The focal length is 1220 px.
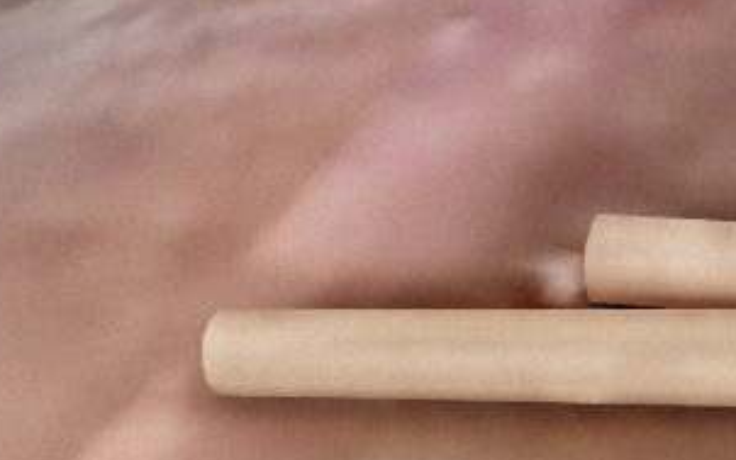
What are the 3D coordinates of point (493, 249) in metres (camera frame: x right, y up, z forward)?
(0.018, -0.003, 0.172)

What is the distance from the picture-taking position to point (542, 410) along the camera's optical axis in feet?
0.474

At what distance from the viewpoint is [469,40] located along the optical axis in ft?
0.738

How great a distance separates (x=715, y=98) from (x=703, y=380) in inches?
2.74

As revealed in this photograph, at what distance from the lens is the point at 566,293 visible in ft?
0.526

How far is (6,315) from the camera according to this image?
185mm

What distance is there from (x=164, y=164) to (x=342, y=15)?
5.5 cm

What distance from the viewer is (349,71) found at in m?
0.225

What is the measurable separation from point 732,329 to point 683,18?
0.310ft

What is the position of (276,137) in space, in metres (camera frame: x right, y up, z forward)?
(-0.016, 0.016, 0.211)

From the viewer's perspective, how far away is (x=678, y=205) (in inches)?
6.71

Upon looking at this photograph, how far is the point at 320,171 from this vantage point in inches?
7.83

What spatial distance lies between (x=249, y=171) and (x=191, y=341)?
0.139 ft

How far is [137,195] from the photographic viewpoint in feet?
0.674

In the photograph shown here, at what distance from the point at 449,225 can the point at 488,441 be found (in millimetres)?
44

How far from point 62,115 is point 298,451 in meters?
0.113

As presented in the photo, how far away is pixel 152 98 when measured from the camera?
23.4cm

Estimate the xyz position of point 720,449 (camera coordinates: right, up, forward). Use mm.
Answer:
(38, -24, 134)
